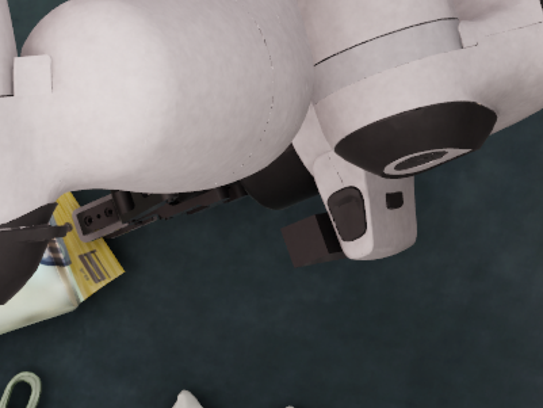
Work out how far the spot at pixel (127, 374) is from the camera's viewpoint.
2.33 metres
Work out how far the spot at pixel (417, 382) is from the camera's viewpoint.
2.32 metres
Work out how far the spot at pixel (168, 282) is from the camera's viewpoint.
2.34 metres
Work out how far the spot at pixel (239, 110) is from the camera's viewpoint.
1.83 metres
